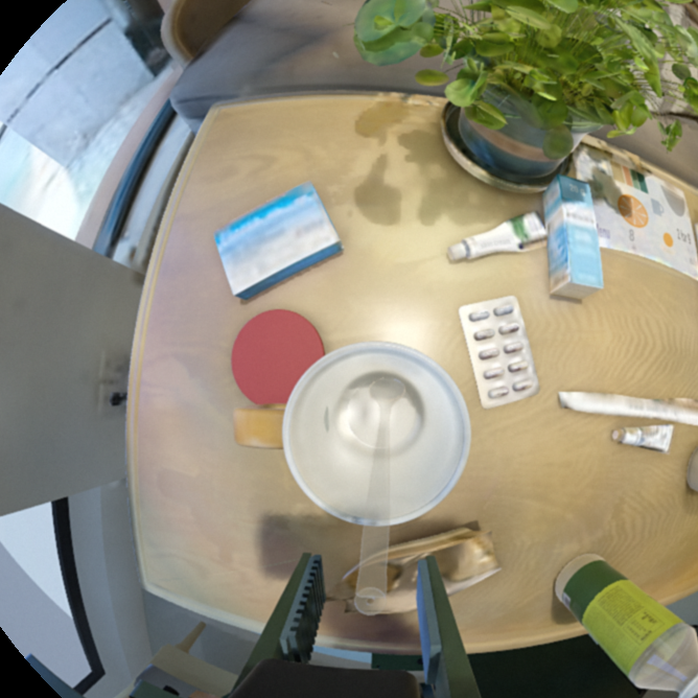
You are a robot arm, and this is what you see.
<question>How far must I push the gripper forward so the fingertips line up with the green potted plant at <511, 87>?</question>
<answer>The green potted plant at <511, 87>: 8.0 cm.</answer>
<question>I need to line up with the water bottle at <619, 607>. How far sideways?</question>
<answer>Close to 19.5 cm to the right.</answer>
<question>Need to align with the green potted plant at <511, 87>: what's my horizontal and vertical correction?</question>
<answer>Shift 10.3 cm to the right and 29.5 cm up.</answer>
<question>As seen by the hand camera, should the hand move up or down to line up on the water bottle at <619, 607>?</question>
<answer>The gripper should go down.</answer>
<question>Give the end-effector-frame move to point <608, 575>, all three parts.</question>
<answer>21.1 cm to the right, 11.7 cm down and 9.5 cm forward from the fingertips.</answer>
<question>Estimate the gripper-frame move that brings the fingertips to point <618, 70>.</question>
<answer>The fingertips will meet point <618, 70> after a gripper-frame move of 16.0 cm to the right, 27.7 cm up and 1.6 cm forward.</answer>
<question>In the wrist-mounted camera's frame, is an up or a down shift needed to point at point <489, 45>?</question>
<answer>Up.</answer>
